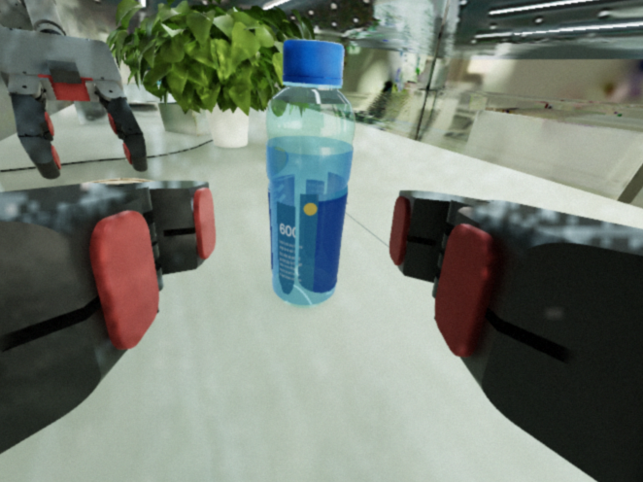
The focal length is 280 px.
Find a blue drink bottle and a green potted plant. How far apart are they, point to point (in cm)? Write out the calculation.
Blue drink bottle: at (312, 233), depth ≈ 21.9 cm
Green potted plant: at (208, 59), depth ≈ 54.9 cm
Offset in the image plane ≈ 43.6 cm
Depth offset = 54.9 − 21.9 = 33.0 cm
Total distance = √(offset in the image plane² + depth offset²) = √(43.6² + 33.0²) = 54.7 cm
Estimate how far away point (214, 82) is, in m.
0.613
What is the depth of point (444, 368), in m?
0.223
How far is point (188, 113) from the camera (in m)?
0.867
